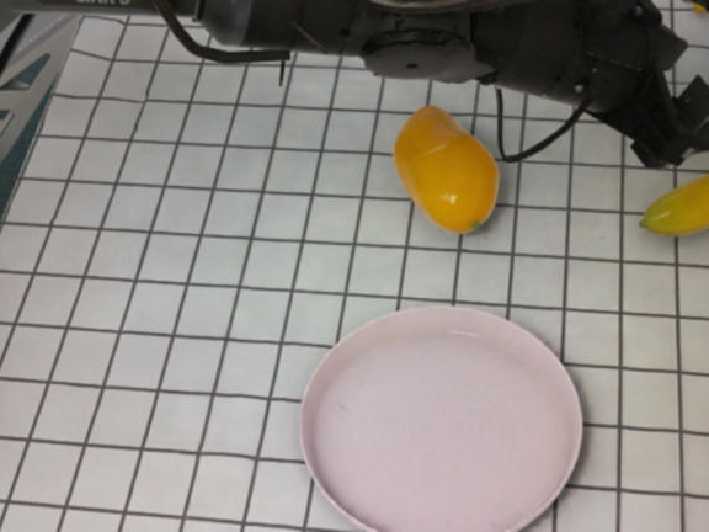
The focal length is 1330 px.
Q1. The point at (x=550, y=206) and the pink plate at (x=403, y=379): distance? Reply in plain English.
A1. Somewhere around 194 millimetres.

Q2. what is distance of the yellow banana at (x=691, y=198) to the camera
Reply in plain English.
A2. That's 957 millimetres.

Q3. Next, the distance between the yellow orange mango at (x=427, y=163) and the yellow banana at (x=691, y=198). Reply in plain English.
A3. Somewhere around 191 millimetres.

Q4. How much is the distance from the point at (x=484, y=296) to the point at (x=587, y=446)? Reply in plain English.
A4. roughly 142 millimetres

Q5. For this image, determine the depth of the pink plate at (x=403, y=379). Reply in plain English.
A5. The depth is 912 millimetres.

